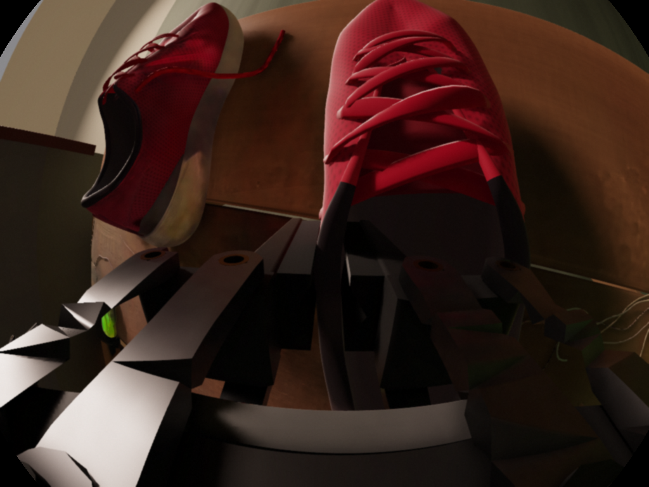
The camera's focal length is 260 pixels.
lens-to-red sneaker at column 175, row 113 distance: 18 cm
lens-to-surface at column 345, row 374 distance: 9 cm
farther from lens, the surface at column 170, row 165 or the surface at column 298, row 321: the surface at column 170, row 165
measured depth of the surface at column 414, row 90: 8 cm
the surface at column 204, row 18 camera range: 17 cm
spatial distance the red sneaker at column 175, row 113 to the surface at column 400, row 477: 25 cm
